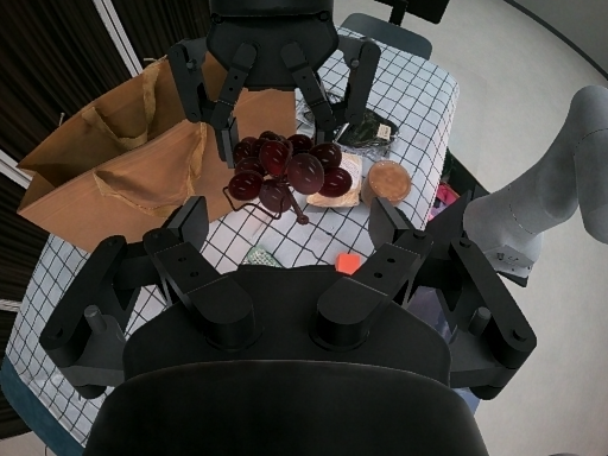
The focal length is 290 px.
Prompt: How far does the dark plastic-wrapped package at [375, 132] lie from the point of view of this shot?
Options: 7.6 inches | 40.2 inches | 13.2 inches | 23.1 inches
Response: 23.1 inches

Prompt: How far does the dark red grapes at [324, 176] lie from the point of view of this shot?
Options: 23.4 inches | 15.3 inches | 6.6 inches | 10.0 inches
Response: 6.6 inches

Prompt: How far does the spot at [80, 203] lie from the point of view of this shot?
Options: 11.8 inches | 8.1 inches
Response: 11.8 inches

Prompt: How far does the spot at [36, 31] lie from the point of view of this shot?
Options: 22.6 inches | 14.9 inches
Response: 14.9 inches

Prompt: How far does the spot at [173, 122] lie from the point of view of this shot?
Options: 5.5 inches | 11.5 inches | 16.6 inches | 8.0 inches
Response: 16.6 inches

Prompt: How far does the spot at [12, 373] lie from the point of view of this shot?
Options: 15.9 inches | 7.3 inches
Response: 15.9 inches

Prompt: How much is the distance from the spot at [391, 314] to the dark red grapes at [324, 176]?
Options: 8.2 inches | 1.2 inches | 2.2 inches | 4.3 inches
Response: 4.3 inches

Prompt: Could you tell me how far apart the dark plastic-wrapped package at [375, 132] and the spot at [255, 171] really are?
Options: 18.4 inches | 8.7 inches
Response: 18.4 inches

